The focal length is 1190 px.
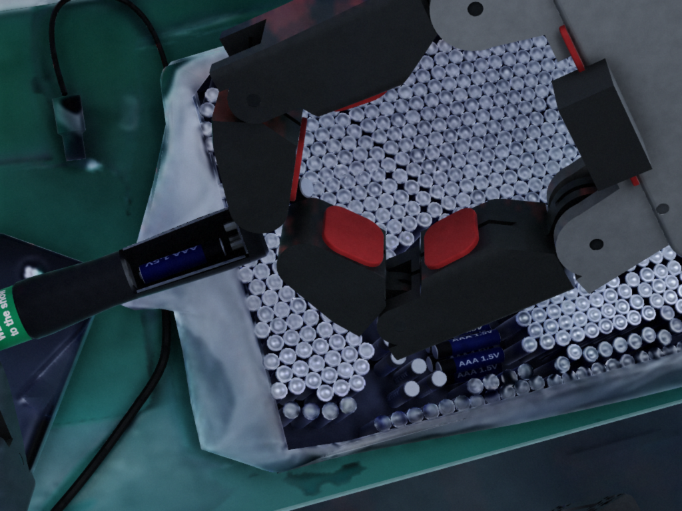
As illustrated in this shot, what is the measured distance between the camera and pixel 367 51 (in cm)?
46.1

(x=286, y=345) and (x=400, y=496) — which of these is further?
(x=400, y=496)

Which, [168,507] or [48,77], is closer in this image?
[168,507]

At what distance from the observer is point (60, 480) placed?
68.9 centimetres

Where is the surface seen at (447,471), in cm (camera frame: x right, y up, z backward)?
(13.7, -27.6, -152.2)

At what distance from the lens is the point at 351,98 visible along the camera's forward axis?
0.473m

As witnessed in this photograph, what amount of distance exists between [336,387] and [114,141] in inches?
8.41

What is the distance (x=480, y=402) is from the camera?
2.325ft

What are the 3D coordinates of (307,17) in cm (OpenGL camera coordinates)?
(-1.3, 9.4, -46.8)

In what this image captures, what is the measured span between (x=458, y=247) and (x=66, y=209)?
0.307 m

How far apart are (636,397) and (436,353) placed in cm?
13.3

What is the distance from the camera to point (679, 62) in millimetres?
456

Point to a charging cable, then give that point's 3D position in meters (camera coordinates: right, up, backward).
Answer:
[72,132], at (-0.163, 0.074, -0.721)

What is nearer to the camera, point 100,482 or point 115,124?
point 100,482

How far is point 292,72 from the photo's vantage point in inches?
18.41

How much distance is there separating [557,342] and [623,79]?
0.294 meters

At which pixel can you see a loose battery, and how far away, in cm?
(482, 337), 74.5 cm

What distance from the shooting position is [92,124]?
0.752m

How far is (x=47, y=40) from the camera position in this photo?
2.497 feet
